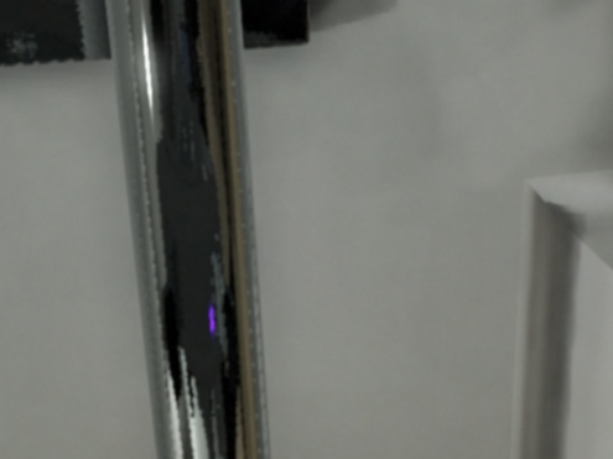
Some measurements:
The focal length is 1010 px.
> So how far away from us is pixel [560, 441] in this picture in cm? Leave out the unit.
25.9
> So how far away from us is pixel [401, 208] in this picture in cm? Leave out the unit.
21.5
> So how far away from us is pixel [141, 55] in this picture in cm? Leave out the unit.
12.7
> So how far away from us is pixel [13, 131] in this picture in cm? Leave out the unit.
18.8
> So how far away from us is pixel [393, 224] in this picture in cm? Leave out the unit.
21.6
> So how far away from us is pixel [560, 93] in this picture in cm? Leave out the unit.
21.6
> Work out how far pixel [417, 234] is from the camera's viewpoint. [cm] Leave out the unit.
21.8
> How far is it from pixel [417, 234] over to pixel [401, 208] in cm? Leave out the unit.
0.7
